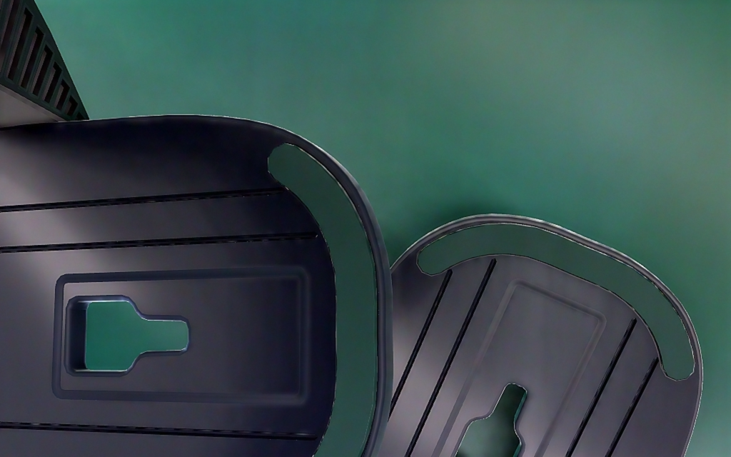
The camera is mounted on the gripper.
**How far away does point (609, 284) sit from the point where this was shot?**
~202 millimetres

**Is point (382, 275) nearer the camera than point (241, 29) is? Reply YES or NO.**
YES

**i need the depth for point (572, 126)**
~252 millimetres

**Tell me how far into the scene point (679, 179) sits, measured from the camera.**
~249 millimetres

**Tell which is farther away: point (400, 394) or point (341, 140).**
Point (341, 140)

